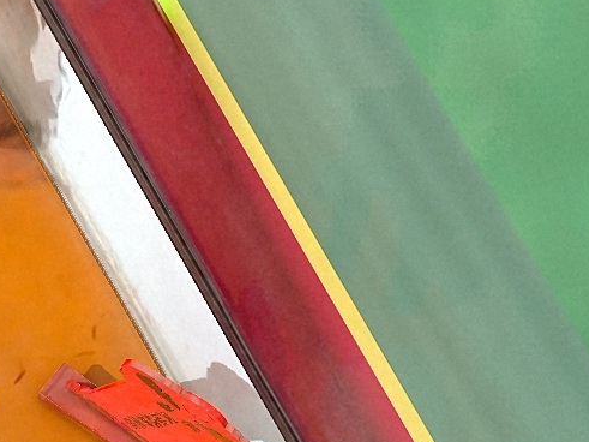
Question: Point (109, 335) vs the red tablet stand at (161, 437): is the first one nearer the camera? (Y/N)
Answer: N

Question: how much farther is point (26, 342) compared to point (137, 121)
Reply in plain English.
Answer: 26.7 cm.

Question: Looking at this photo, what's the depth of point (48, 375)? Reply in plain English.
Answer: 81.6 cm or so.

